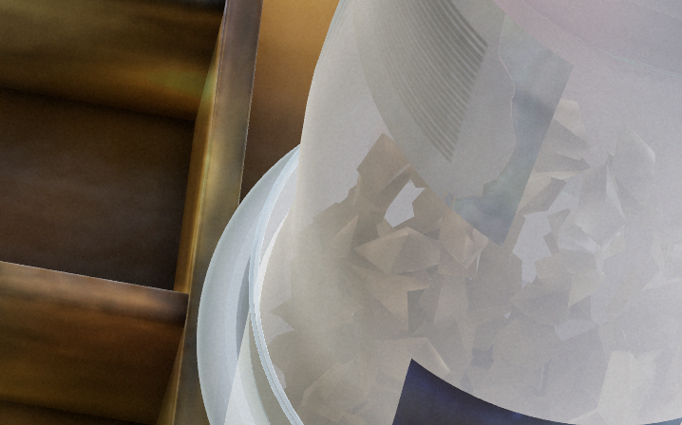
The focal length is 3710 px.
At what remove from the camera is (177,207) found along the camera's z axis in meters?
0.649

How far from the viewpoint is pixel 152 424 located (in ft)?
2.061

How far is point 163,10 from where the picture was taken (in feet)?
2.056

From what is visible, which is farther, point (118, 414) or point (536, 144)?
point (118, 414)

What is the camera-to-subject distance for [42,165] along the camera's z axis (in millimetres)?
648

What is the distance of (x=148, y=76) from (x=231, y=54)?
35 mm

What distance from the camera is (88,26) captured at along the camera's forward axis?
633 millimetres

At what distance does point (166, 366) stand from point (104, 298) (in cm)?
2.1

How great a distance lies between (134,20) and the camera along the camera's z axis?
63.0 centimetres

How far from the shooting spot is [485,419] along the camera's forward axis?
520mm

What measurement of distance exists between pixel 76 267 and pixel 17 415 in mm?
30

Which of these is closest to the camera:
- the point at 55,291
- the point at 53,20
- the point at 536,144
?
the point at 536,144

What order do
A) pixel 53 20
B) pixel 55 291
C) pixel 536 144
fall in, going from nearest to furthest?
pixel 536 144 → pixel 55 291 → pixel 53 20

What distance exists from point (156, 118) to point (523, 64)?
216mm

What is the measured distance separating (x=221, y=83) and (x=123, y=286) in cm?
4.0

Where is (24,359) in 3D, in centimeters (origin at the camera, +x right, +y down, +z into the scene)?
(-5.2, 2.4, 61.2)

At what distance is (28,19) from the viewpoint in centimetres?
63.4

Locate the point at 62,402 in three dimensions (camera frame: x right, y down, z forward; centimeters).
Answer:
(-4.7, 3.2, 62.4)

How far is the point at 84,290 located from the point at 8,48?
0.216 ft

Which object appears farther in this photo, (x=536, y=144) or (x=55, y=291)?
(x=55, y=291)

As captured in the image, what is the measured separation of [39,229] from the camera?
2.107ft

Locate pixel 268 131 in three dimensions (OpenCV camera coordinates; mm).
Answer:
(-13, -14, 659)
